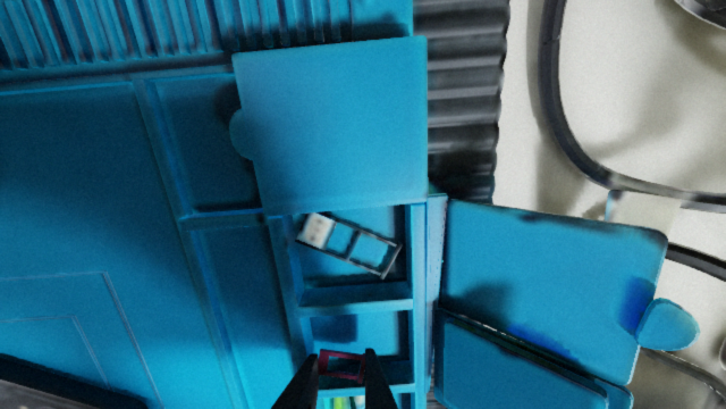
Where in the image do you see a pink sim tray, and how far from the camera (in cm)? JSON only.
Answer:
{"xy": [322, 364], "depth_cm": 9.5}

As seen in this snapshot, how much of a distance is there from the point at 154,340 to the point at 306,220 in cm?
9.1

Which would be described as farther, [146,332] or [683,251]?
[146,332]

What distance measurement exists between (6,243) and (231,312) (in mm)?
89

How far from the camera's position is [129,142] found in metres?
0.084

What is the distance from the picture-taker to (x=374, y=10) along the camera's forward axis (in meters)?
0.071

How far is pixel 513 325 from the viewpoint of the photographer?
0.240ft

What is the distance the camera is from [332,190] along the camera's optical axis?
3.01 inches

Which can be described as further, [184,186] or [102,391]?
[102,391]

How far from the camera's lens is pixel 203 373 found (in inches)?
4.44

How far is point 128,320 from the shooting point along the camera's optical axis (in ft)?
0.342

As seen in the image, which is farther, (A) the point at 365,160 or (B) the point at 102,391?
(B) the point at 102,391

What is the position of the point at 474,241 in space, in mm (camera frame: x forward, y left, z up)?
(76, -35, -12)

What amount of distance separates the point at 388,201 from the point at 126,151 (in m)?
0.093

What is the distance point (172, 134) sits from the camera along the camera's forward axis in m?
0.083

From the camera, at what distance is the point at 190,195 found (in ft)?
0.292

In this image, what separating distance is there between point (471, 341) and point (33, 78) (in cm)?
16.5

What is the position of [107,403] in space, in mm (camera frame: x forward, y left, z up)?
(109, 115, -90)
